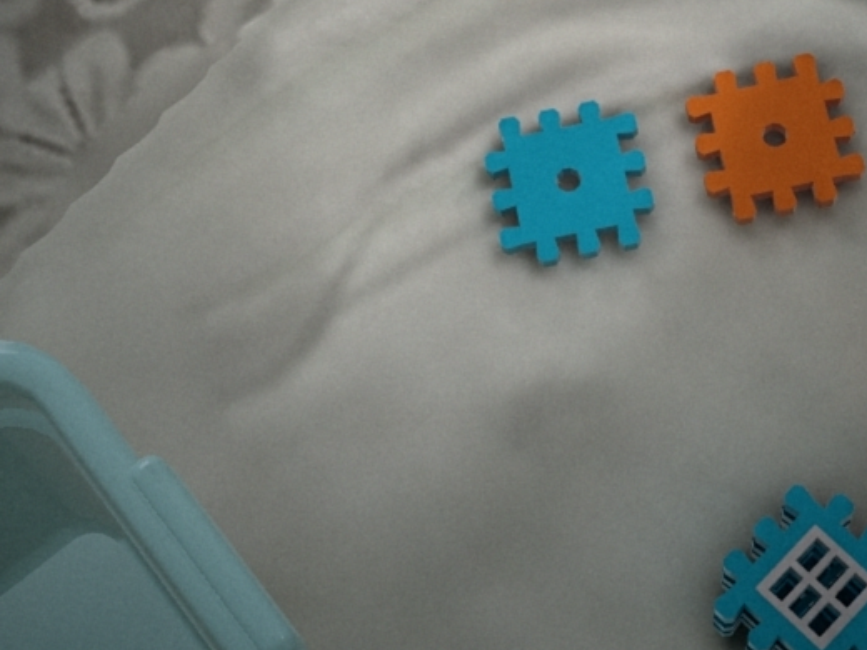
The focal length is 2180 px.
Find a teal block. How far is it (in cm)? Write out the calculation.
Location: (552, 152)
Edges: (492, 199), (646, 168)
Size in the image = sqrt((646 - 492)^2 + (199 - 168)^2) = 157 px
Actual size ≈ 4.8 cm
Depth = focal length * actual size / size in the image = 2180 * 4.8 / 157 = 66.6 cm
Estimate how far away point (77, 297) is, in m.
0.67
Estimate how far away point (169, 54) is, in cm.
69.3
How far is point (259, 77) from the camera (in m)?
0.69
